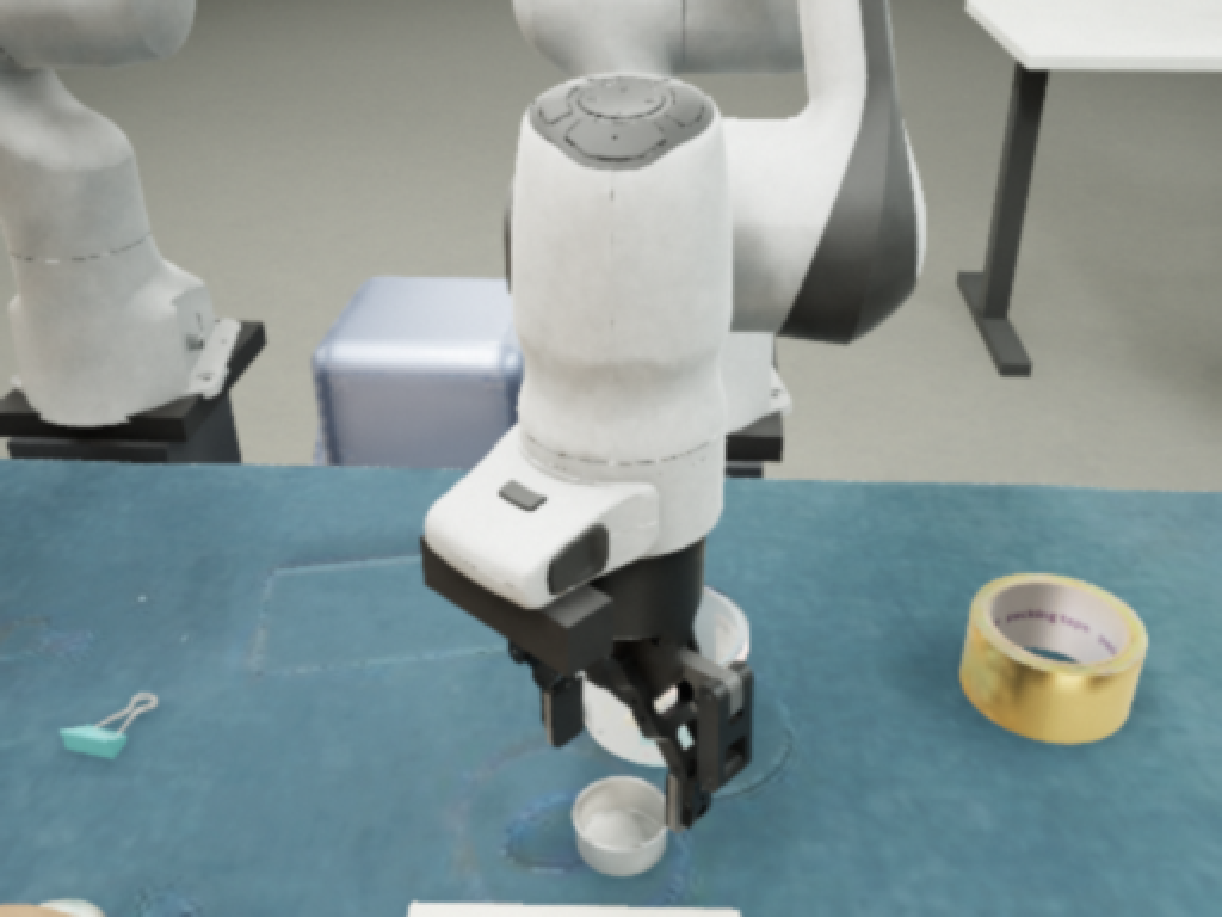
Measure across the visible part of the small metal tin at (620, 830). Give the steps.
Actual size ~ 5.3 cm
Endpoints: (620, 776), (620, 876)
Apparent size = 876 - 776 = 100 px
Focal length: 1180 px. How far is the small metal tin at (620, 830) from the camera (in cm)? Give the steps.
Depth = focal length * actual size / apparent size = 1180 * 5.3 / 100 = 62.5 cm
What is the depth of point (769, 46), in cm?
81.5
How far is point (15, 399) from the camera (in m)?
1.024
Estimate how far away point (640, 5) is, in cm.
80.7
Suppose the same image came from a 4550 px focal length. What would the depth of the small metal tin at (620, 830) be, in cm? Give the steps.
Depth = focal length * actual size / apparent size = 4550 * 5.3 / 100 = 241.2 cm
